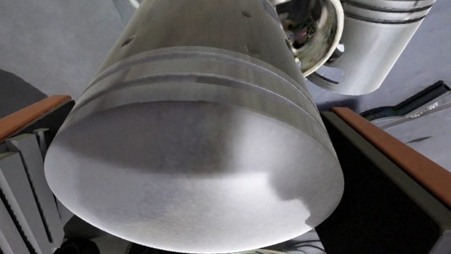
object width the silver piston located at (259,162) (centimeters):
5.0
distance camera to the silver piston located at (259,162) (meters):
0.033
